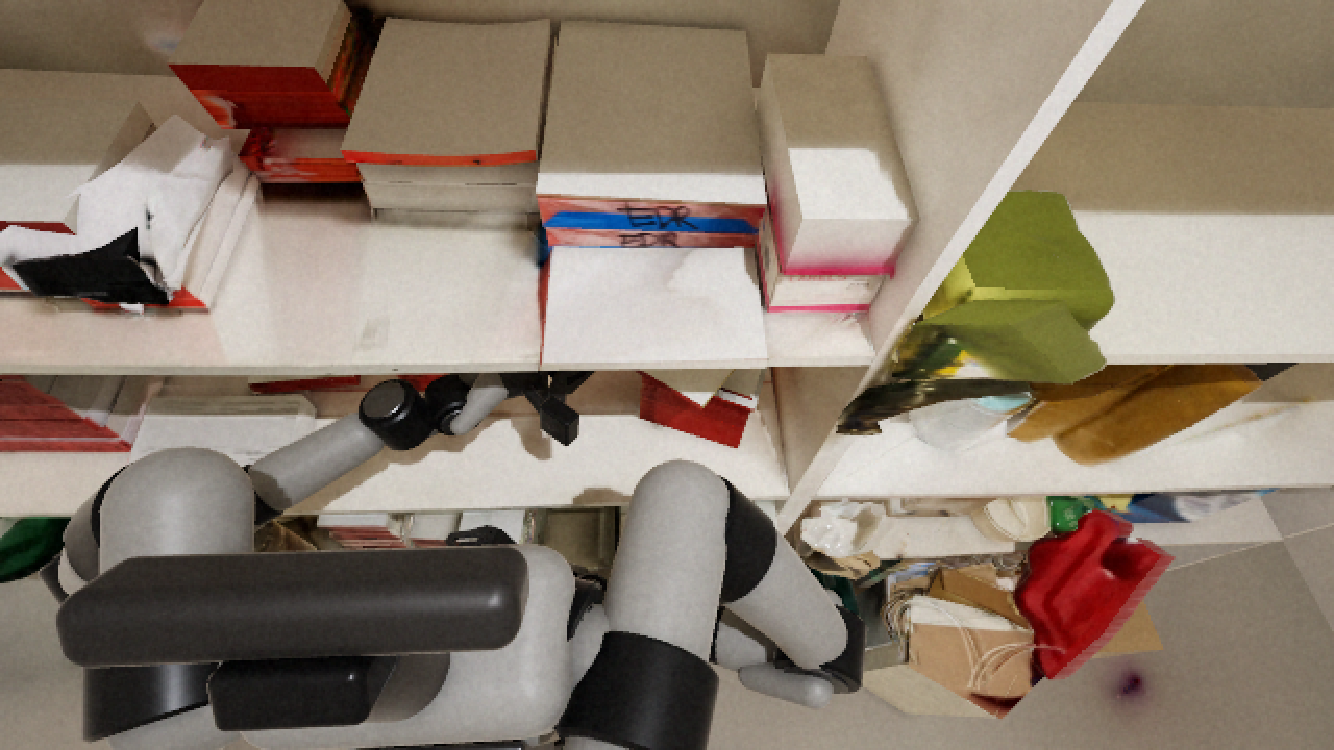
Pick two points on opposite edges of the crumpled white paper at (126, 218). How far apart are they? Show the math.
Physical size ≈ 11.8 cm
Edge pixels: (98, 177), (177, 293)
Apparent size = √((177 − 98)² + (293 − 177)²) = 140 px
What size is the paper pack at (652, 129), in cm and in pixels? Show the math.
Physical size ≈ 21.3 cm
Edge pixels: (546, 122), (758, 136)
Apparent size = √((758 − 546)² + (136 − 122)²) = 212 px
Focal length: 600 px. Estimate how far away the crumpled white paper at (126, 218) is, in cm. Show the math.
Distance from the camera = focal length × physical size / apparent size = 600 × 11.8 / 140 = 50.6 cm
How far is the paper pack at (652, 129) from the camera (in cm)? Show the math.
Distance from the camera = focal length × physical size / apparent size = 600 × 21.3 / 212 = 60.3 cm
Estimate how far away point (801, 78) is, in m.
0.57
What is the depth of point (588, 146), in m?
0.58
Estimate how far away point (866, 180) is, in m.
0.50
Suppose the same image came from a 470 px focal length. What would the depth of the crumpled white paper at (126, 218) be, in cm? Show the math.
Distance from the camera = focal length × physical size / apparent size = 470 × 11.8 / 140 = 39.6 cm
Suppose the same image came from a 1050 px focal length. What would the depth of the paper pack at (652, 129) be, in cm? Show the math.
Distance from the camera = focal length × physical size / apparent size = 1050 × 21.3 / 212 = 105.5 cm
